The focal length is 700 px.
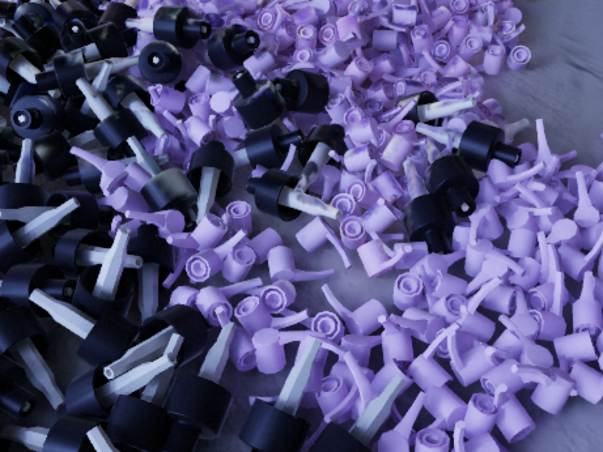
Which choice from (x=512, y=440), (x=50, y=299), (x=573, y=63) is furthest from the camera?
(x=573, y=63)

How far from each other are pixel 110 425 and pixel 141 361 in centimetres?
3.4

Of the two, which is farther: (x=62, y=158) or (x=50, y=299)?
(x=62, y=158)

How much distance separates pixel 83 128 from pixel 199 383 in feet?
0.765

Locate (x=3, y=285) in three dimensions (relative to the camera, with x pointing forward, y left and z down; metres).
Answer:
(0.388, 0.163, 0.033)

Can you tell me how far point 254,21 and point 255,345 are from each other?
0.897ft

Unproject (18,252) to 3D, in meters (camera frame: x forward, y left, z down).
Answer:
(0.404, 0.161, 0.015)

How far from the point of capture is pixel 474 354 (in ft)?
1.178

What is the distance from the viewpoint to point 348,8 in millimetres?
545

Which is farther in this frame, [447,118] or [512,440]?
[447,118]

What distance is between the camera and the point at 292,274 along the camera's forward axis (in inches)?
16.15

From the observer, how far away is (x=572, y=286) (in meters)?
0.412

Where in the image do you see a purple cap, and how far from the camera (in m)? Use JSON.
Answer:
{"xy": [398, 12], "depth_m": 0.542}

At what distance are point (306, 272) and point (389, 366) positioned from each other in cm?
8.5

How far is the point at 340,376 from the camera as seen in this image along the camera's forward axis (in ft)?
1.166

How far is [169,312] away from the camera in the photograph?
0.367 m

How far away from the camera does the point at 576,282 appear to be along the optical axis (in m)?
0.414

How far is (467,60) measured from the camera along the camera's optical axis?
1.868 feet
